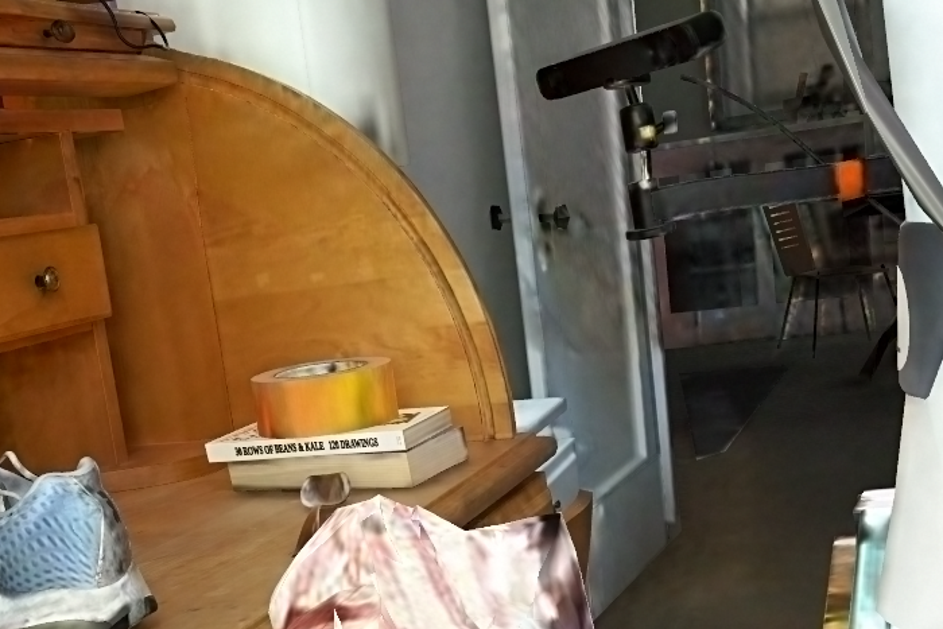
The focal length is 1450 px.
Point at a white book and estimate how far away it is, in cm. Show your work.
Pixel: (422, 424)
Endpoints: (205, 447), (452, 425)
Size in pixels = sqrt((452 - 205)^2 + (447 - 425)^2) = 248 px
Actual size ≈ 20.5 cm
Depth = focal length * actual size / size in pixels = 1450 * 20.5 / 248 = 119.9 cm
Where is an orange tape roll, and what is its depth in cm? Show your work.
Pixel: (369, 384)
Endpoints: (254, 407), (394, 388)
Size in pixels = sqrt((394 - 254)^2 + (407 - 388)^2) = 141 px
Actual size ≈ 11.5 cm
Depth = focal length * actual size / size in pixels = 1450 * 11.5 / 141 = 118.3 cm
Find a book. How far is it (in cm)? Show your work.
Pixel: (416, 459)
Endpoints: (233, 488), (468, 451)
Size in pixels = sqrt((468 - 233)^2 + (488 - 451)^2) = 238 px
Actual size ≈ 19.8 cm
Depth = focal length * actual size / size in pixels = 1450 * 19.8 / 238 = 120.6 cm
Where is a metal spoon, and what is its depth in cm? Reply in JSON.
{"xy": [319, 485], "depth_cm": 112.9}
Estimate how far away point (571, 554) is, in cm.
61.7
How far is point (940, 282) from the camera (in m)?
0.45
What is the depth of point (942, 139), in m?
0.44
